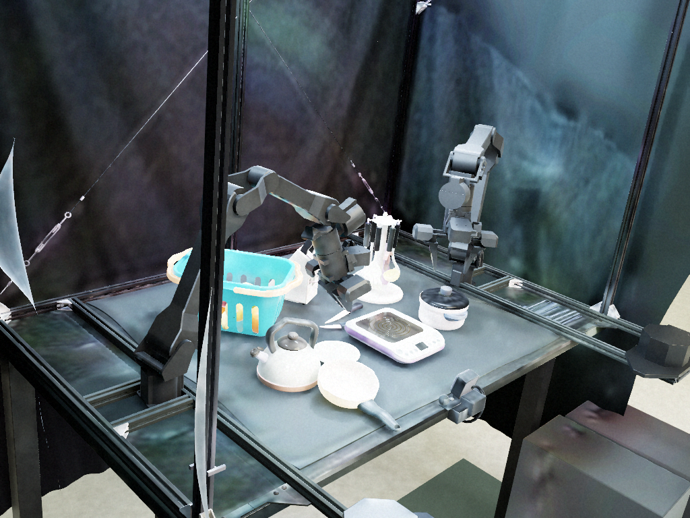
More than 0.05 m wide: is that true of the toy kettle at (294, 371)? Reply YES or NO.

YES

Please give distance of the toy basket at (270, 303) from the toy cooker at (396, 336). In metres, please. No need to be exact. Digits only.

0.3

